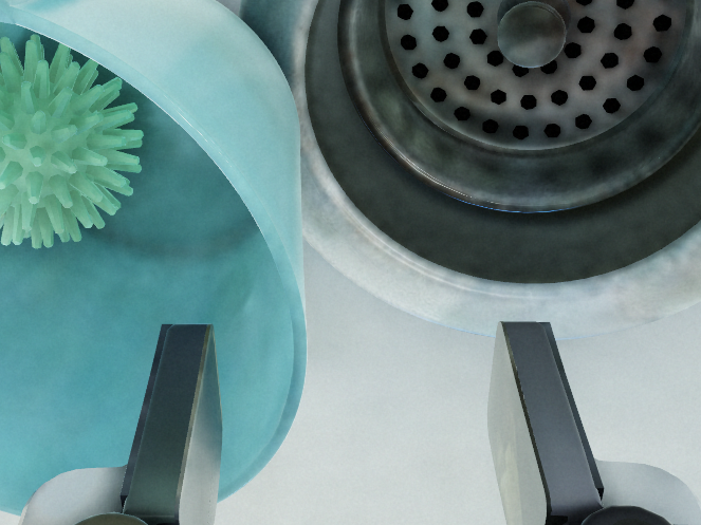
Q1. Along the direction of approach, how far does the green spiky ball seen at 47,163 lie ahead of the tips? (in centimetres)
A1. 4.1 centimeters

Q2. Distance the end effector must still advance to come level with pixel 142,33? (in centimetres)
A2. 1.8 centimeters

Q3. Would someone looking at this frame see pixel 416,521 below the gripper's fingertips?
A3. yes

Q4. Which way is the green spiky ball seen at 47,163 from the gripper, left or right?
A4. left

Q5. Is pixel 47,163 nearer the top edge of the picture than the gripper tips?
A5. yes

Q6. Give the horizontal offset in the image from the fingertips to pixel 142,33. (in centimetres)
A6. left: 3.1 centimeters

